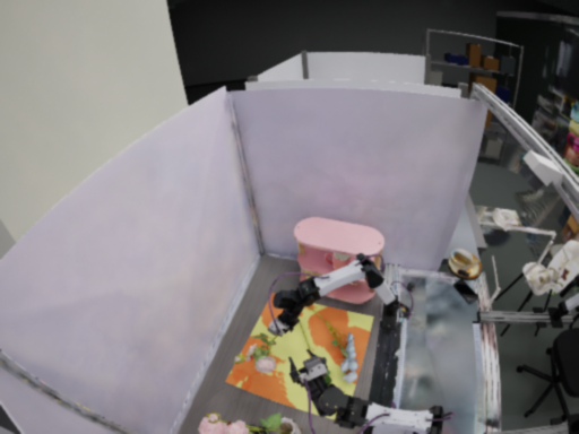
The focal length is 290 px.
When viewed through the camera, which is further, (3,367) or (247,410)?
(247,410)

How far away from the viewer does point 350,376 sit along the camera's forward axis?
102.9 centimetres

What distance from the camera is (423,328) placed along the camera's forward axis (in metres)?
1.188

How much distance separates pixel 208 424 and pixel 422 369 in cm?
92.1

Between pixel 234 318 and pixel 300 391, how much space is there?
498 millimetres

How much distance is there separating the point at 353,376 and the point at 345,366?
5.8 cm

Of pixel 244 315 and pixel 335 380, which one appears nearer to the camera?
pixel 335 380

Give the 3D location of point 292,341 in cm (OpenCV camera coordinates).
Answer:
(1.3, 56.5, 122.8)

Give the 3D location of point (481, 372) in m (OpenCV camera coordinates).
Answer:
(0.842, 0.683, 0.949)

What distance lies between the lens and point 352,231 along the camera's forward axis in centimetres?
123.8

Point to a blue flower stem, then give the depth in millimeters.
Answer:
(350,346), 1126 millimeters

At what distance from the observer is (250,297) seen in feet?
4.760

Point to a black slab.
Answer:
[459,285]

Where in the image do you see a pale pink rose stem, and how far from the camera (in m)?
(267, 365), 0.852 m

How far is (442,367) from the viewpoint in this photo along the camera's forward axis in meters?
1.015

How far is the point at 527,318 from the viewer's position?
3.462 ft

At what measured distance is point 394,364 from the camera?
1074mm

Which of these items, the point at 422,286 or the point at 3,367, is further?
the point at 422,286

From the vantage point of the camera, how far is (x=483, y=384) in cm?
90.1

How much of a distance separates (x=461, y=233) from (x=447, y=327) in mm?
722
